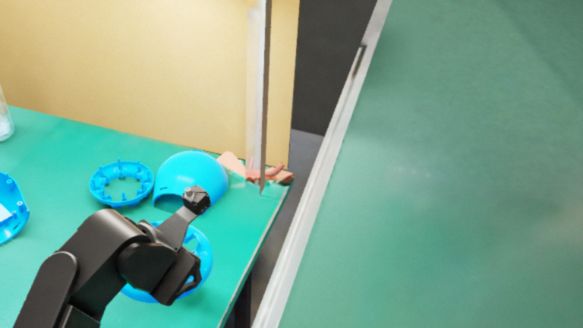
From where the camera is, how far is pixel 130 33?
1013 mm

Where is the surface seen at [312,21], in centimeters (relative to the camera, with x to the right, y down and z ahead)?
(7.9, -53.8, 214.7)

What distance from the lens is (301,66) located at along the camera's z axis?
89.73 inches

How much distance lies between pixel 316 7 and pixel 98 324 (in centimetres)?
170.7

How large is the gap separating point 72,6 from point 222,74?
0.965 ft

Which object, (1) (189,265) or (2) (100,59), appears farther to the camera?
(2) (100,59)

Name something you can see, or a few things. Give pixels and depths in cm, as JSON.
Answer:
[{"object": "blue plastic ring", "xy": [115, 167], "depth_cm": 105.3}]

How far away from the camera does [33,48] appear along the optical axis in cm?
109.9

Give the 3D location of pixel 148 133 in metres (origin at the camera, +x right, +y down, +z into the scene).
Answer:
(-0.290, -0.062, 1.150)

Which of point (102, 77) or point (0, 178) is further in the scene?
point (102, 77)

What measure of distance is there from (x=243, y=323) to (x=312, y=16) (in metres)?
1.24

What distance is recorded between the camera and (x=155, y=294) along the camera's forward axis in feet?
2.22

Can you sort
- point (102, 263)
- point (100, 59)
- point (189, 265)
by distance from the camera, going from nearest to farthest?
point (102, 263) < point (189, 265) < point (100, 59)

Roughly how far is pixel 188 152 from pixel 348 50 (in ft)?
4.18

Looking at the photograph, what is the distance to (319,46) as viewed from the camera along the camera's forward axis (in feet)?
7.22

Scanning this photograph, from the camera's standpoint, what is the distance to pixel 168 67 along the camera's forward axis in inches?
40.78

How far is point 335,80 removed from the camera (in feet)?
7.46

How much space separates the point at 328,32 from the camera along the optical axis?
84.80 inches
